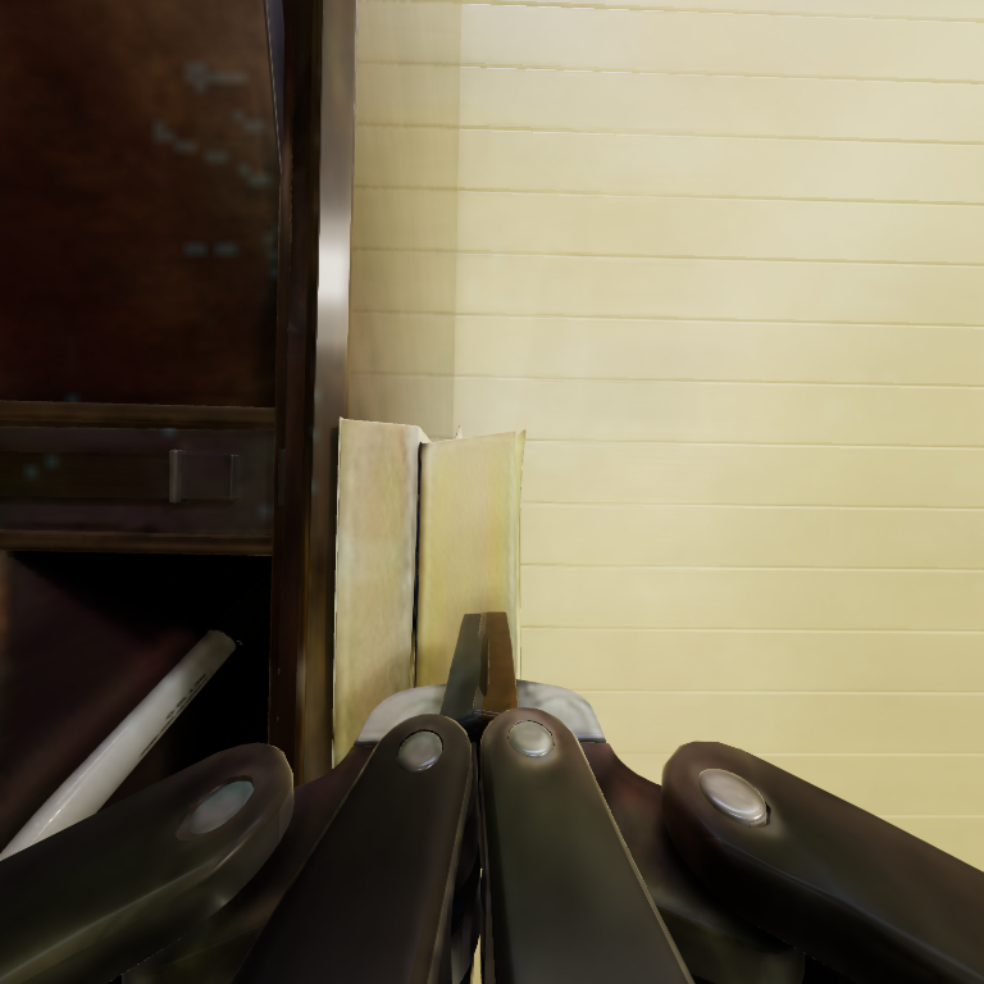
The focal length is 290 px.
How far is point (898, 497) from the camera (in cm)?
39.4
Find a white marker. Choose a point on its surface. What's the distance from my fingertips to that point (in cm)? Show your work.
Where the fingertips would meet: at (485, 651), depth ≈ 7.8 cm
White marker: at (172, 689), depth ≈ 14.0 cm
Forward = object depth - fingertip depth = 14.0 - 7.8 = 6.2 cm
Right of the fingertips ≈ -15.2 cm
Down from the fingertips ≈ 5.3 cm
Distance = sqrt(forward^2 + right^2 + down^2) = sqrt(6.2^2 + (-15.2)^2 + 5.3^2) = 17.3 cm
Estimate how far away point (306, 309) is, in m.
0.093
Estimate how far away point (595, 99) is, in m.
0.390
